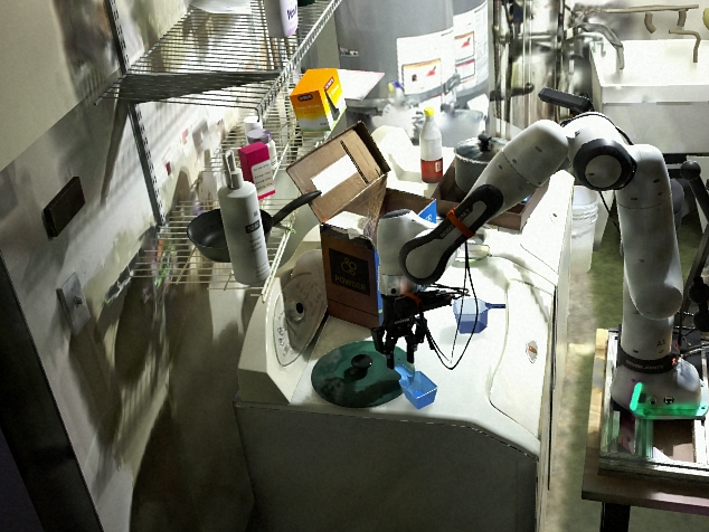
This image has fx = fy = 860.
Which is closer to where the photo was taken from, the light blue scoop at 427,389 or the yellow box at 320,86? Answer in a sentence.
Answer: Of the light blue scoop at 427,389 and the yellow box at 320,86, nearest the camera position is the light blue scoop.
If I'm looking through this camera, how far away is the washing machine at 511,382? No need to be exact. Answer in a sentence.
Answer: Relative to the camera, the washing machine at 511,382 sits at a depth of 2.0 m.
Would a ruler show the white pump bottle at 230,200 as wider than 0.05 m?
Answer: Yep.
